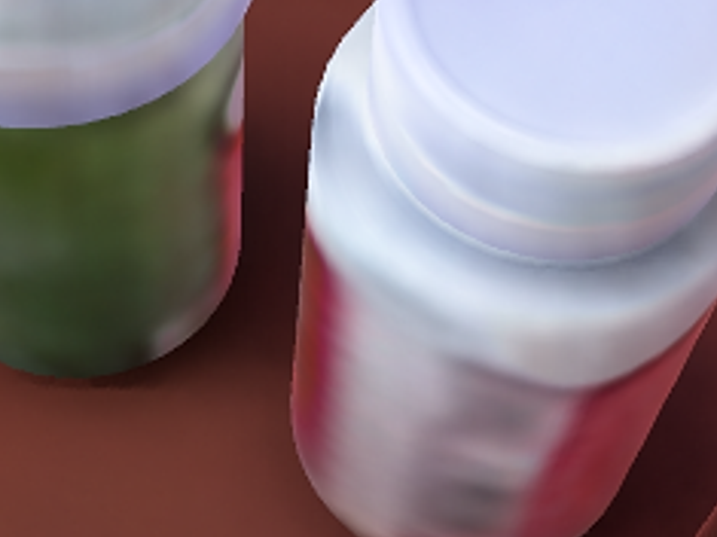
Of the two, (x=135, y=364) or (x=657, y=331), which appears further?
(x=135, y=364)

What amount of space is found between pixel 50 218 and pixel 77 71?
1.23 inches

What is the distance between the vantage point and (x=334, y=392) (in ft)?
0.69

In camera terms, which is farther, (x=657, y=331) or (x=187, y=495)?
(x=187, y=495)

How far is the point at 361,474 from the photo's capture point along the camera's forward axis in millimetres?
220

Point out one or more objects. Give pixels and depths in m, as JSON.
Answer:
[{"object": "pill bottle", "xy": [520, 169], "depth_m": 0.159}]

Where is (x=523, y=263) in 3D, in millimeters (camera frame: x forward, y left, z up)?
(173, -16, 0)

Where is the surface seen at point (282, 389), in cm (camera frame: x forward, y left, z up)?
(25.0, 1.0, -1.6)

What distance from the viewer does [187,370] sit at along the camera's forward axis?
0.820 ft

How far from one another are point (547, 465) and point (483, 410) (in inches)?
0.69

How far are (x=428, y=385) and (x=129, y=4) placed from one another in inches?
1.95

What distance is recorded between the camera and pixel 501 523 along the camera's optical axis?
0.22 meters

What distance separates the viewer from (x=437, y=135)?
0.16 m

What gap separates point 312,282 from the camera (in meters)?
0.20

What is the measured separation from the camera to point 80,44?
0.18 meters

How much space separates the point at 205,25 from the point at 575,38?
0.139 feet

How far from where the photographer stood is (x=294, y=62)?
0.903ft
